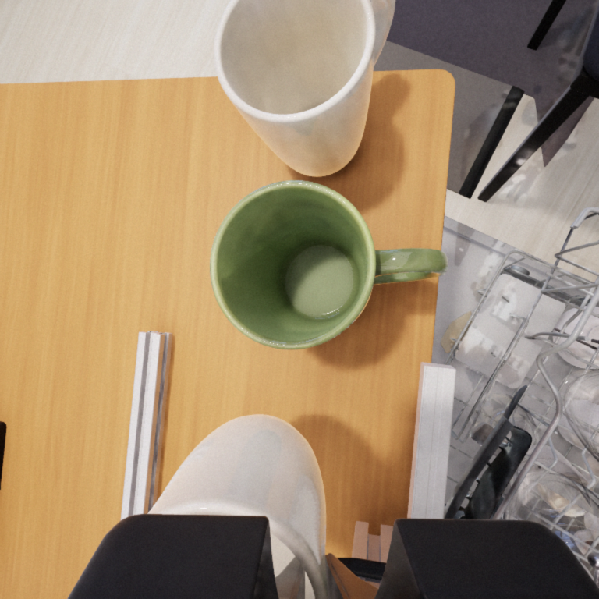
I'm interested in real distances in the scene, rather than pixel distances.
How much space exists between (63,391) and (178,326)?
12.7 cm

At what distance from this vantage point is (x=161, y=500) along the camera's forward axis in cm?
12.7

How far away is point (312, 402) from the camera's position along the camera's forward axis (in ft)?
0.942

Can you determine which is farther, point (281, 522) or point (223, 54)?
point (223, 54)

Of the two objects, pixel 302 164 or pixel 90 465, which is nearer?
pixel 302 164

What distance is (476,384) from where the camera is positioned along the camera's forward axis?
689 mm

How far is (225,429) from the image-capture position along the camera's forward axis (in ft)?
0.562

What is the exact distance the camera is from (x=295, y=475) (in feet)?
0.476

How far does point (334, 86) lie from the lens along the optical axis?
0.264 m

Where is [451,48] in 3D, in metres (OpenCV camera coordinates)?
(0.408, -0.675, 0.994)

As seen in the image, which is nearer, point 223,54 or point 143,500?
point 223,54

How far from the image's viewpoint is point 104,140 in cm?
33.1

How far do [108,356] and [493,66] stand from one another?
1.146m

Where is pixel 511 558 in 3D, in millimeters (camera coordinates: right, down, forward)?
(24, 29, 41)

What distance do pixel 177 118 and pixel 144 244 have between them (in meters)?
0.111

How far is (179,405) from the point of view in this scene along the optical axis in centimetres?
30.9

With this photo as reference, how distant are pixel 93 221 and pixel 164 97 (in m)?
0.125

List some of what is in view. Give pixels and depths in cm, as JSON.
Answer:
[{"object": "green cup", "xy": [290, 235], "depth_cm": 25.9}, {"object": "dishwasher rack", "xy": [495, 485], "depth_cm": 33.8}]
